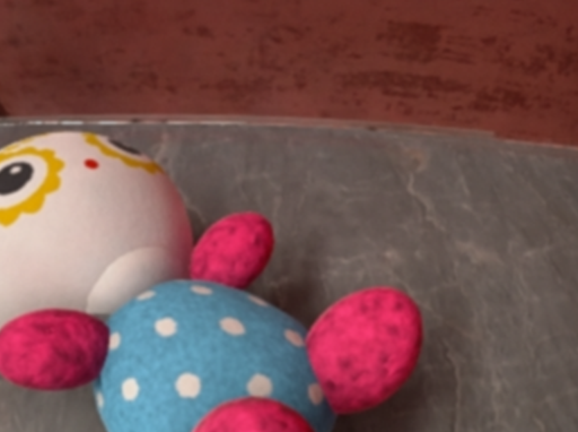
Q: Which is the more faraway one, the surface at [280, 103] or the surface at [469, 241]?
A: The surface at [280, 103]
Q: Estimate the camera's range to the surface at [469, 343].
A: 9.8 inches
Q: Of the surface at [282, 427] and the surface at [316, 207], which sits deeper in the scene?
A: The surface at [316, 207]
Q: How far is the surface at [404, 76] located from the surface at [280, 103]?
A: 3.5 inches
